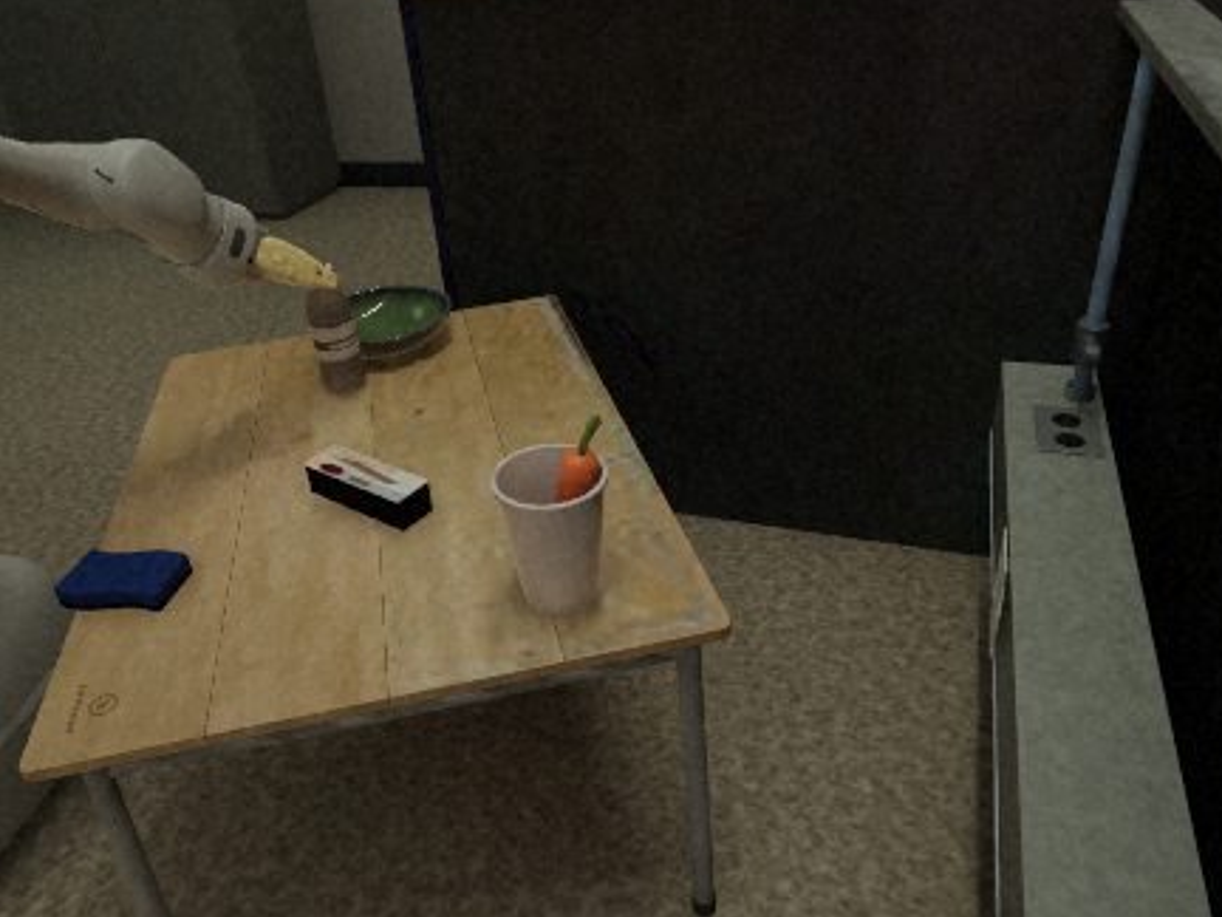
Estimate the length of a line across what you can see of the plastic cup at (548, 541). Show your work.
True size ≈ 15.2 cm
Edges: (548, 444), (548, 613)
Size in pixels = 613 - 444 = 169 px
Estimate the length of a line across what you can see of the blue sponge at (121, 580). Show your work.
True size ≈ 12.3 cm
Edges: (59, 580), (186, 580)
Size in pixels = 186 - 59 = 127 px
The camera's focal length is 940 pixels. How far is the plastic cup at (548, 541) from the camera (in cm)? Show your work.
Depth = focal length × true size / size in pixels = 940 × 15.2 / 169 = 84.5 cm
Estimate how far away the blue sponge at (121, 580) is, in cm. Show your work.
Depth = focal length × true size / size in pixels = 940 × 12.3 / 127 = 91.0 cm
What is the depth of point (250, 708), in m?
0.790
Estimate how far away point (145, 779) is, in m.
1.316
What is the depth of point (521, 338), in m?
1.377
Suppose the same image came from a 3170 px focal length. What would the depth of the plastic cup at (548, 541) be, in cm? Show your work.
Depth = focal length × true size / size in pixels = 3170 × 15.2 / 169 = 285.1 cm
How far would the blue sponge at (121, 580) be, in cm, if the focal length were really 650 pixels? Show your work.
Depth = focal length × true size / size in pixels = 650 × 12.3 / 127 = 63.0 cm
